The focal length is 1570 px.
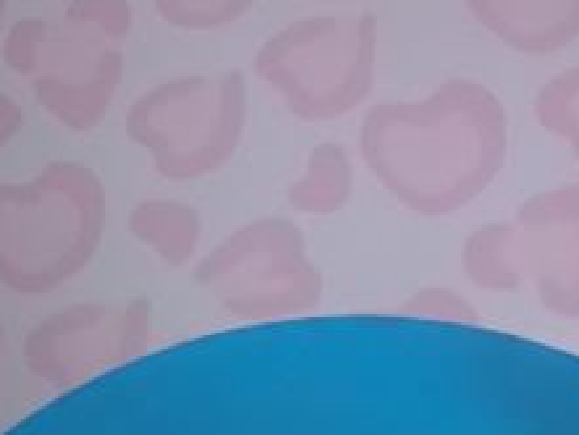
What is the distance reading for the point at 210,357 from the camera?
0.102 meters

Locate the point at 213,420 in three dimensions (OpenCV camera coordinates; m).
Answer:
(-0.005, 0.013, 0.101)

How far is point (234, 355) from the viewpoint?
0.335 feet

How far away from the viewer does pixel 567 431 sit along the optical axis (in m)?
0.100

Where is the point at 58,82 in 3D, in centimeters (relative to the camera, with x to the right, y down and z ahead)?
(-12.2, -7.1, 83.2)

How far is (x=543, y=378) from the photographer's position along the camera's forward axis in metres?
0.101

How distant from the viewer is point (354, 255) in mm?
777

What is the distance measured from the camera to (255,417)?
10.1cm

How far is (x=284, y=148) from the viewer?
0.800m

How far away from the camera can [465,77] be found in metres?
0.794

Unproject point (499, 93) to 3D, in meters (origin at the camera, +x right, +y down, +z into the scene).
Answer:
(0.105, -0.063, 0.789)

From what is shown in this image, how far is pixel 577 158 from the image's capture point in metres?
0.772
